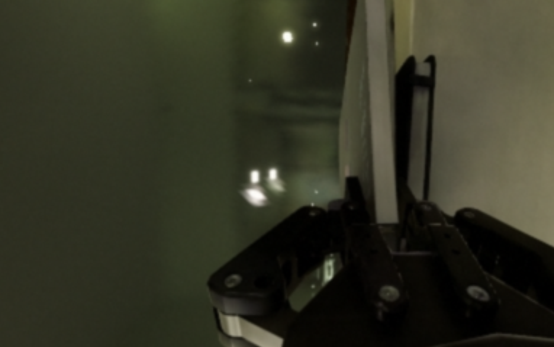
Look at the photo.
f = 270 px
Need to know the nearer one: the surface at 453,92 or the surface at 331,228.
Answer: Going with the surface at 331,228.
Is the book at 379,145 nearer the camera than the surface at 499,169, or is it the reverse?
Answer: The book at 379,145 is nearer the lens.
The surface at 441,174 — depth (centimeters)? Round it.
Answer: About 22 centimeters.
